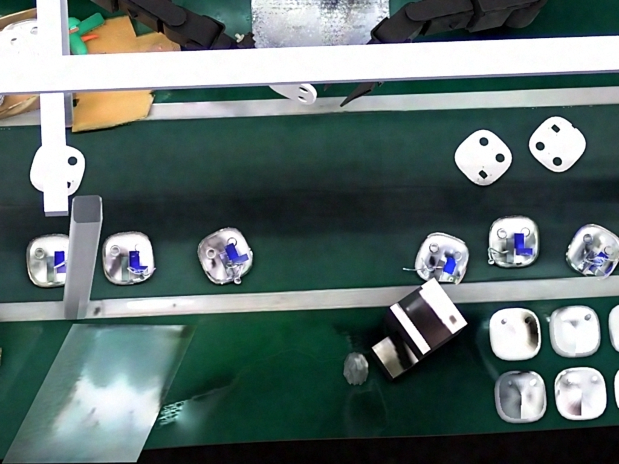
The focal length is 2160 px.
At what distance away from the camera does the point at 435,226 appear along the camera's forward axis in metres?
4.693

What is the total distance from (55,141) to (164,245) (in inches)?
41.09

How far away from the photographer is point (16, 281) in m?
4.601

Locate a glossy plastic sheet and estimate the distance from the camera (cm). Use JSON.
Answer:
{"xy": [93, 382], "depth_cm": 453.9}

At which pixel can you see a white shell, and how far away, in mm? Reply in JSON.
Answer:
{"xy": [520, 398], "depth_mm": 4590}

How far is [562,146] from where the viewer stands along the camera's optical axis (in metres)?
4.750

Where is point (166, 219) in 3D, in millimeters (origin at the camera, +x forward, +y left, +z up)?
(4655, 308, 28)

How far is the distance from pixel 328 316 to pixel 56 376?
59.0 centimetres

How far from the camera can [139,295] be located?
15.128 ft

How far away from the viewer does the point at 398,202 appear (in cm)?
469.9

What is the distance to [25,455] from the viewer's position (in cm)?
449.4

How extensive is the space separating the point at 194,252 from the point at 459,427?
67.8 cm

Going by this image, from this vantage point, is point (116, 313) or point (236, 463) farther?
point (236, 463)

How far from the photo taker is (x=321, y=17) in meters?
4.756

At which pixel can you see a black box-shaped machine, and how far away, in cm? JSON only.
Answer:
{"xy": [413, 321], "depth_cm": 447.8}

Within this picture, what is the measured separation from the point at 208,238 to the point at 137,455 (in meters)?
0.486

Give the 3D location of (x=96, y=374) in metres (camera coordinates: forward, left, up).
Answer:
(4.543, 0.448, -0.300)

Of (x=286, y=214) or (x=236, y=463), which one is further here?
(x=236, y=463)

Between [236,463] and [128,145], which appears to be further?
[236,463]

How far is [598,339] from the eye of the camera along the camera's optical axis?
4.633 metres
